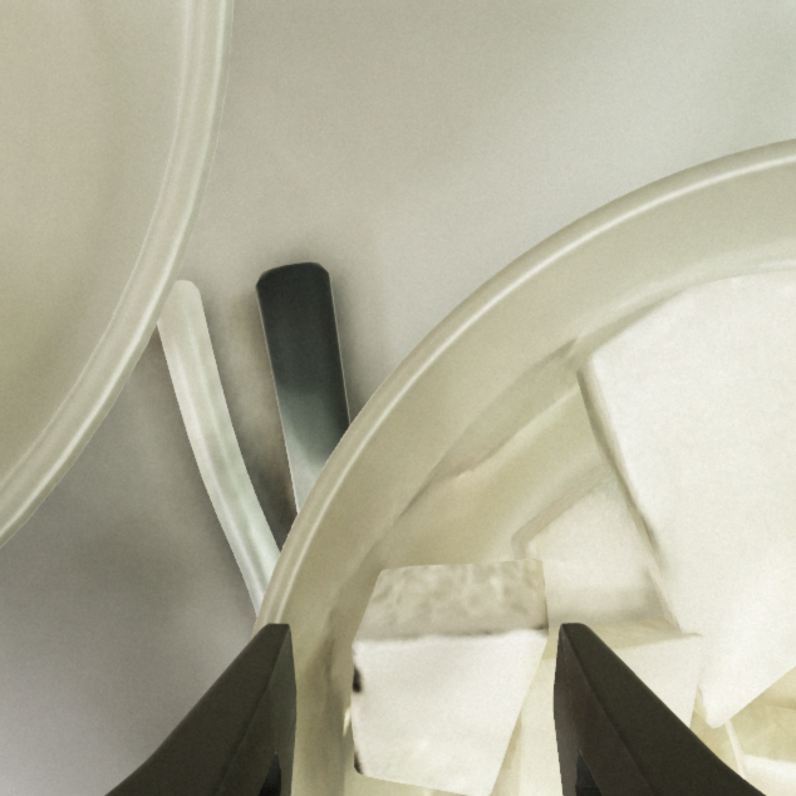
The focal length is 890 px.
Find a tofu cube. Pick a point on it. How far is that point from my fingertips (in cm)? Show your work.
Where the fingertips would meet: at (424, 662), depth: about 11.0 cm
Tofu cube: at (462, 661), depth: about 12.5 cm
Ahead = object depth - fingertip depth = 12.5 - 11.0 = 1.5 cm
Right of the fingertips: about 0.6 cm
Down from the fingertips: about 0.4 cm
Total distance = sqrt(ahead^2 + right^2 + down^2) = sqrt(1.5^2 + 0.6^2 + 0.4^2) = 1.7 cm
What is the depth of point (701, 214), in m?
0.12
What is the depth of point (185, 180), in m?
0.12
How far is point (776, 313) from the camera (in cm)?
13.5
